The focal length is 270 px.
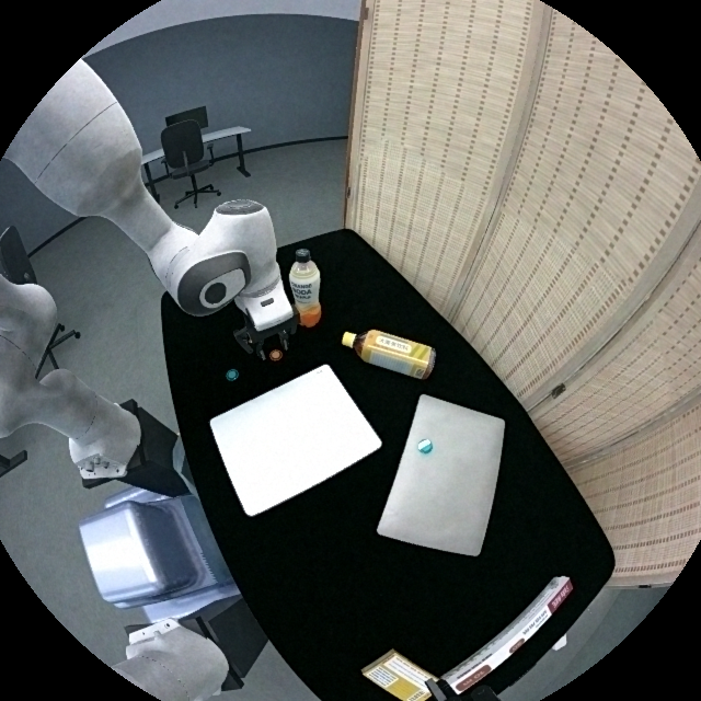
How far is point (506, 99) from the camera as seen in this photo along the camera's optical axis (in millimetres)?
384

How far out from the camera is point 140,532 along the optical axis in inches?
13.41

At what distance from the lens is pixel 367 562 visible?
0.382 meters

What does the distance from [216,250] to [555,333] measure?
628mm

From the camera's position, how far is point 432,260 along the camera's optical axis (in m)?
0.882

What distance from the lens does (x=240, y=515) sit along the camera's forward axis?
1.362ft

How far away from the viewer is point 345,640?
28.5cm

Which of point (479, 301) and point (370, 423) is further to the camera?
point (479, 301)

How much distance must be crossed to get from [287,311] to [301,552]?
1.366 ft

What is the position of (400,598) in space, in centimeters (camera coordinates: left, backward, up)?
(-8.8, -33.9, -43.8)

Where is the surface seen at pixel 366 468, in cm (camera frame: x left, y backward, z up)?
(-3.0, -48.8, -22.4)

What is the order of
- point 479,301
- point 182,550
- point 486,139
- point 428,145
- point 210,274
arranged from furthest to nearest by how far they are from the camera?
point 479,301 → point 428,145 → point 486,139 → point 182,550 → point 210,274

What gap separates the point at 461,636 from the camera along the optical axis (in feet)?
0.912

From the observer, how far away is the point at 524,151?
0.445 metres

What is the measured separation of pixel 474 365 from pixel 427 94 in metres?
0.741

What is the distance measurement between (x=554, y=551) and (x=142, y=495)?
1198mm

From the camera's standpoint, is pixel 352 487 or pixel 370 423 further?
pixel 370 423
